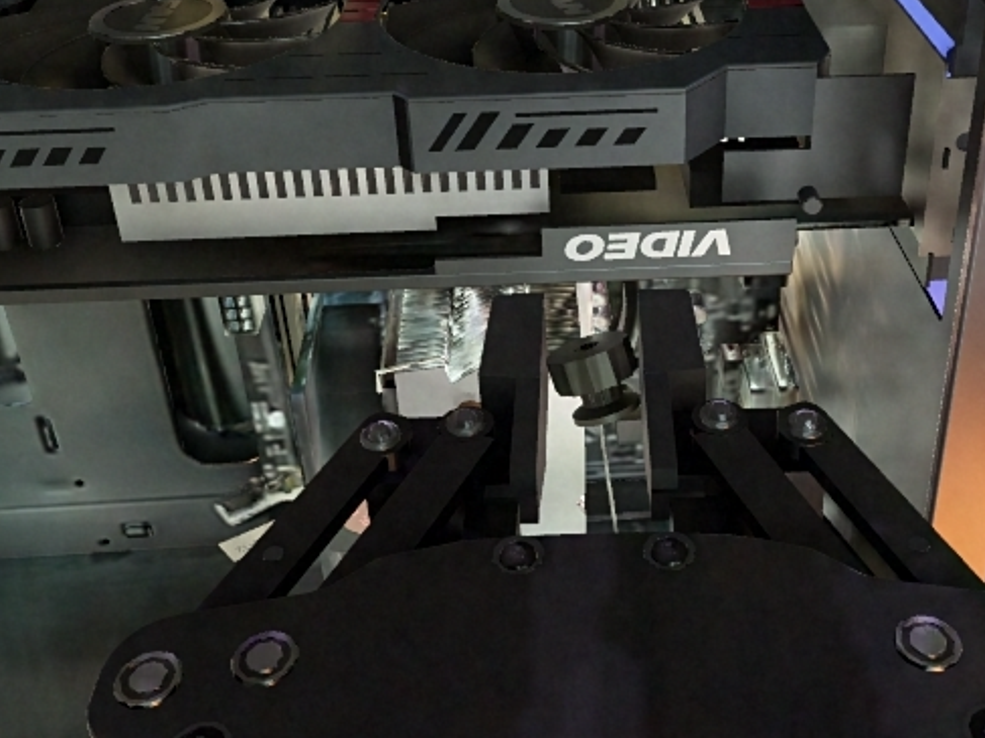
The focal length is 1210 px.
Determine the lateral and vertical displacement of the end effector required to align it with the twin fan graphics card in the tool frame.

2.3 cm left, 1.3 cm up.

